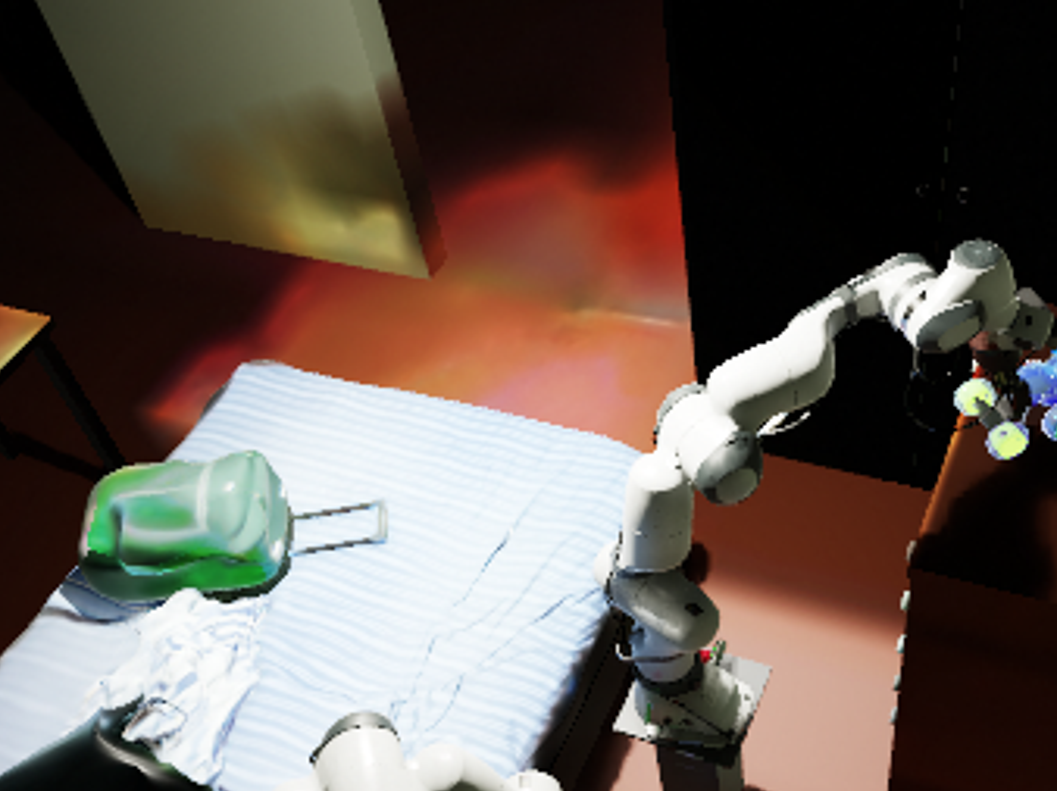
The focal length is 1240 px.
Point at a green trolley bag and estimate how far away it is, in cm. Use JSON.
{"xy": [161, 520], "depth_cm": 259.6}
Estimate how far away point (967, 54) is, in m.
2.250
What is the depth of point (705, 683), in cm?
226.2
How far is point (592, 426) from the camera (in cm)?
348.5
